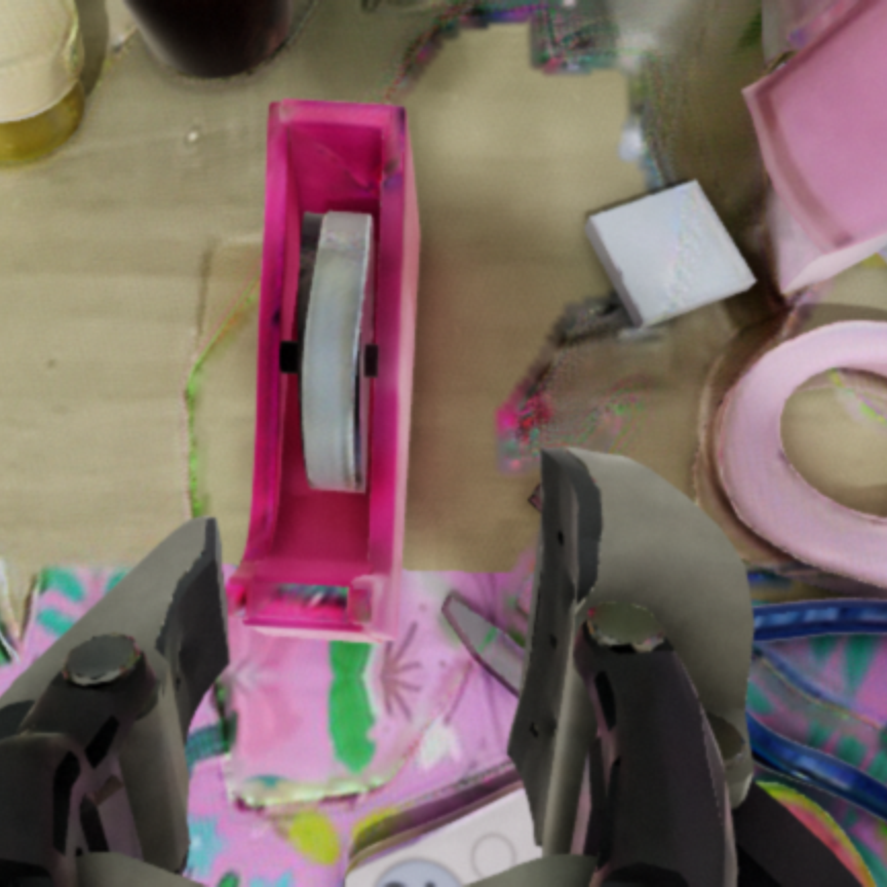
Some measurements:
**The blue handled pliers at (x=812, y=614) within 400 mm of the fingers' ends?**
Yes

**The tape roll at (x=331, y=290) within 60 mm of the fingers' ends?**
No

